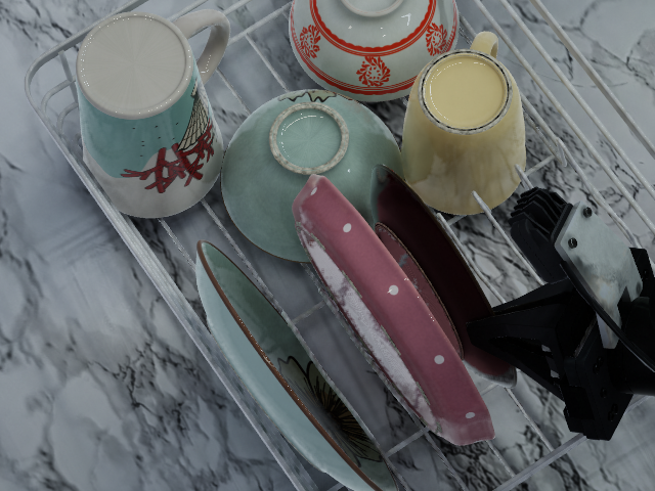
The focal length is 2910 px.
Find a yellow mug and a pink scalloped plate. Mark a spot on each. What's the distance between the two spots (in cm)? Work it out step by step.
Yellow mug: pixel (461, 97), depth ≈ 182.5 cm
Pink scalloped plate: pixel (460, 418), depth ≈ 174.2 cm
Gap in the image plane ≈ 19.7 cm
Depth gap = 182.5 - 174.2 = 8.3 cm
Total distance = √(gap in the image plane² + depth gap²) = √(19.7² + 8.3²) = 21.4 cm
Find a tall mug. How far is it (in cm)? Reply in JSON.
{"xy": [162, 137], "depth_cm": 182.0}
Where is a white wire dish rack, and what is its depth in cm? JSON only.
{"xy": [148, 260], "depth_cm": 187.4}
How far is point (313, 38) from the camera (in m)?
1.924
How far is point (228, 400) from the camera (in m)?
1.896
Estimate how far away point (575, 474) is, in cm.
186.7
